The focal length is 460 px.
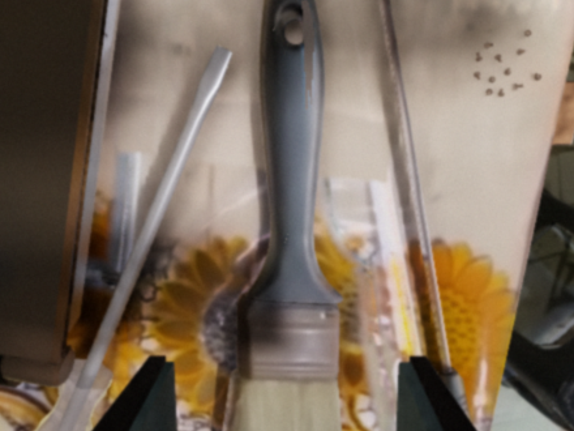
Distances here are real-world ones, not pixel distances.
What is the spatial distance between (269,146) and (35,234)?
82 mm

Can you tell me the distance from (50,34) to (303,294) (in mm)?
121

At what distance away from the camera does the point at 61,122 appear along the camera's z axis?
143mm

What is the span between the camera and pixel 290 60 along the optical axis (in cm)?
15.8

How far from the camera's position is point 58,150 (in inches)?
5.73

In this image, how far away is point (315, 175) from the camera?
168 millimetres

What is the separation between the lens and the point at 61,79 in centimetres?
14.1

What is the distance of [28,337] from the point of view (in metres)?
0.160

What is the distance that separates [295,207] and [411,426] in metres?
0.085

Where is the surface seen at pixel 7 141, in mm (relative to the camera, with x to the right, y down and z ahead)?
(-87, -23, 145)

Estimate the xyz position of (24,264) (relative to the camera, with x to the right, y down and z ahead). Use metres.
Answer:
(-0.086, 0.016, 0.154)

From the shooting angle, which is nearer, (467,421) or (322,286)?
(467,421)

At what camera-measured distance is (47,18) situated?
0.137m

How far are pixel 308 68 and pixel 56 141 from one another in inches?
3.36

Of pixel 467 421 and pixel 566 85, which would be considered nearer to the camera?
pixel 467 421

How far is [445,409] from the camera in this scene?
9.6cm

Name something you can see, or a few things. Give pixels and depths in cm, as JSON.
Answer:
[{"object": "black handled screwdriver", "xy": [454, 387], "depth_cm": 18.2}]
